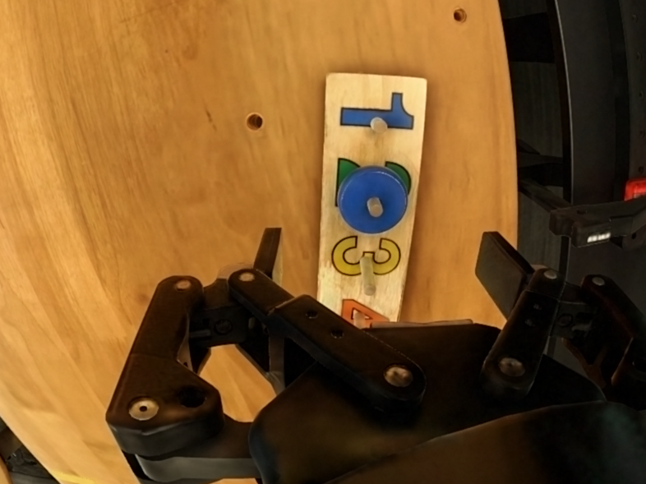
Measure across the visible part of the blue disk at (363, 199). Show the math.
Real size ≈ 3.8 cm
Opposite edges: (336, 199), (408, 199)
Size in the image = 408 - 336 = 72 px
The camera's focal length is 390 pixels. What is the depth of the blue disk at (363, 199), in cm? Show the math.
Depth = focal length × real size / size in the image = 390 × 3.8 / 72 = 20.6 cm
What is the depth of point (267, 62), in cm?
20.3
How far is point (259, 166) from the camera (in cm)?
22.3
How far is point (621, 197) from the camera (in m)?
0.207
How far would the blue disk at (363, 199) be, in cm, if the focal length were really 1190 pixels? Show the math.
Depth = focal length × real size / size in the image = 1190 × 3.8 / 72 = 62.8 cm
